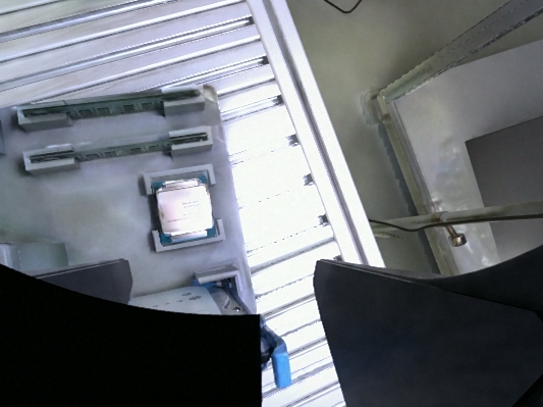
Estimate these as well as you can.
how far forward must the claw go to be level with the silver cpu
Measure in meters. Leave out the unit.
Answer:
0.156
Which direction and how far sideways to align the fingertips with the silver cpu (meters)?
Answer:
0.028 left
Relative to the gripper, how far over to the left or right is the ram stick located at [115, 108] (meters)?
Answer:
0.090 left
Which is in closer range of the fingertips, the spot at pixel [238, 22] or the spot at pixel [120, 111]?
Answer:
spot at pixel [120, 111]
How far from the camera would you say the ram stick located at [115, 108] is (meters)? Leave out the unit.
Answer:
0.308
